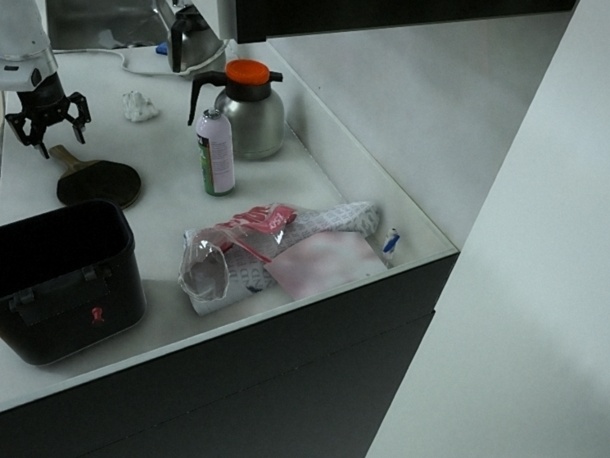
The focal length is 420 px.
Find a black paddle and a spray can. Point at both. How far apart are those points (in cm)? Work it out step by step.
Black paddle: pixel (97, 176), depth ≈ 85.2 cm
Spray can: pixel (207, 131), depth ≈ 75.4 cm
Offset in the image plane ≈ 26.1 cm
Depth offset = 85.2 - 75.4 = 9.8 cm
Total distance = sqrt(offset in the image plane^2 + depth offset^2) = sqrt(26.1^2 + 9.8^2) = 27.9 cm
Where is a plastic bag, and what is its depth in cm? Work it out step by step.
Position in the image: (255, 228)
Edge pixels: (181, 285), (290, 203)
Span in the image = sqrt((290 - 181)^2 + (285 - 203)^2) = 136 px
Actual span ≈ 20.5 cm
Depth = focal length * actual span / span in the image = 420 * 20.5 / 136 = 63.3 cm
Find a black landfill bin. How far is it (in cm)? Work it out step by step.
Position in the image: (66, 266)
Edge pixels: (30, 217), (71, 354)
Span in the image = sqrt((71 - 30)^2 + (354 - 217)^2) = 143 px
Actual span ≈ 19.4 cm
Depth = focal length * actual span / span in the image = 420 * 19.4 / 143 = 57.0 cm
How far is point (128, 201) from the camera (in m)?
0.811
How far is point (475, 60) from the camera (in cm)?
49.6
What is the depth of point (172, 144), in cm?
97.6
